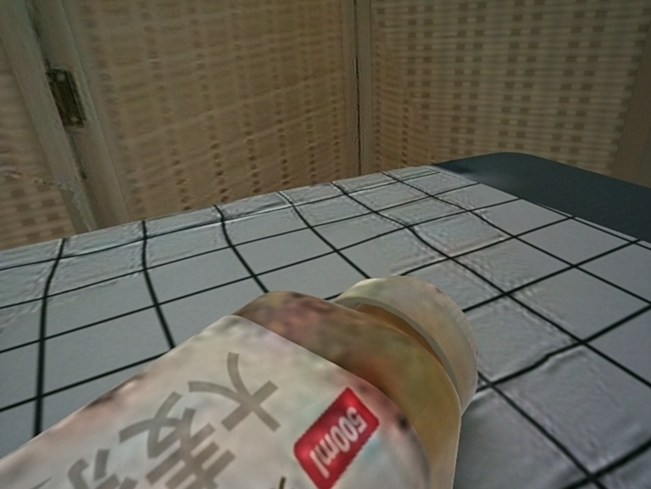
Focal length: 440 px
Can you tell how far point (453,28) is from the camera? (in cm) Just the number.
62.4

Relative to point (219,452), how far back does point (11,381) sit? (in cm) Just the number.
10.2

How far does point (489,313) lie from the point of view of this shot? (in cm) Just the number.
19.1

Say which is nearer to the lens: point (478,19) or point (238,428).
point (238,428)

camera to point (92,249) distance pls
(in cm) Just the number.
26.7

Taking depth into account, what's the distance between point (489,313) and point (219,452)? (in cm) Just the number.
15.2

